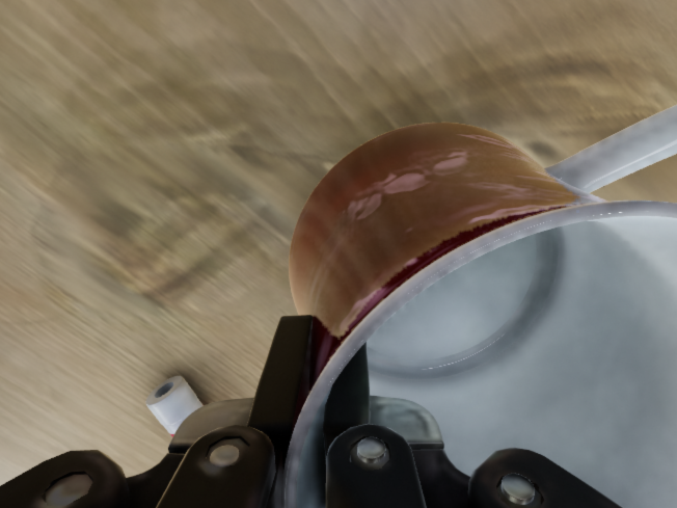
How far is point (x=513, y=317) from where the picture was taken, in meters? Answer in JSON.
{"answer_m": 0.164}
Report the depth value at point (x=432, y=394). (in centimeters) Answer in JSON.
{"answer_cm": 15.8}
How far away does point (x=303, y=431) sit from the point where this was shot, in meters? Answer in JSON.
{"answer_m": 0.067}
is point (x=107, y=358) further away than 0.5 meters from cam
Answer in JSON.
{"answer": false}
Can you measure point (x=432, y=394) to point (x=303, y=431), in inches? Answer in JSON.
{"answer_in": 4.0}
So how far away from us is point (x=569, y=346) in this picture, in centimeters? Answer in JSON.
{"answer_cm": 13.9}
